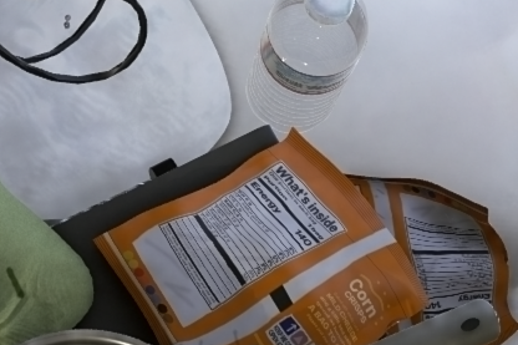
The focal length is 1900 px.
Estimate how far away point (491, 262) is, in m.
1.261
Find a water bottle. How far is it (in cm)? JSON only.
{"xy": [293, 41], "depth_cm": 118.6}
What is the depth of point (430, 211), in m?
1.262
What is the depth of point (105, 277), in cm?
108.7
